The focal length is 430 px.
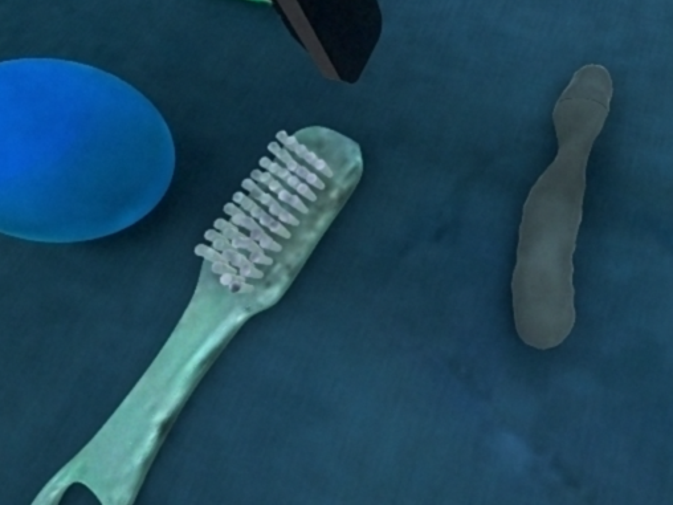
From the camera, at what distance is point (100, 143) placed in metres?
0.163

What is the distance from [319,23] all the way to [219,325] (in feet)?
0.382

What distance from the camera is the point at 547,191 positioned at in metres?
0.131

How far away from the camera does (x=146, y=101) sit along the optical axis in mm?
182

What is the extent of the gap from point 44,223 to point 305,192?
0.078m

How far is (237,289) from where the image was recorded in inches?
6.45

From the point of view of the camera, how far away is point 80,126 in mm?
160

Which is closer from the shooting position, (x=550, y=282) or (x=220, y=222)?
(x=550, y=282)

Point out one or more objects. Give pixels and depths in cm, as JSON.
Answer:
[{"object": "mint green brush", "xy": [326, 172], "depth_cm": 16.9}, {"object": "grey stick", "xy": [550, 240], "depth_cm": 12.5}, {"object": "blue ball", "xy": [82, 175], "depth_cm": 16.3}]

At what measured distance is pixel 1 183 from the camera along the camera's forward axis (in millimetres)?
160

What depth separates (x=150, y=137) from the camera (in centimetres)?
17.5

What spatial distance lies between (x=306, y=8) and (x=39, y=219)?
122 millimetres

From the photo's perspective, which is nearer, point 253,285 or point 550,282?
point 550,282

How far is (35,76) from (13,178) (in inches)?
1.28

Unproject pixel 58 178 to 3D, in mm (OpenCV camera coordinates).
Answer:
(-78, -25, 161)

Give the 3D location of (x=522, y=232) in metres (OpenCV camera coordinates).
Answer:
(0.065, -0.007, 0.136)

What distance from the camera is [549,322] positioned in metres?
0.120

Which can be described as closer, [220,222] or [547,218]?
[547,218]
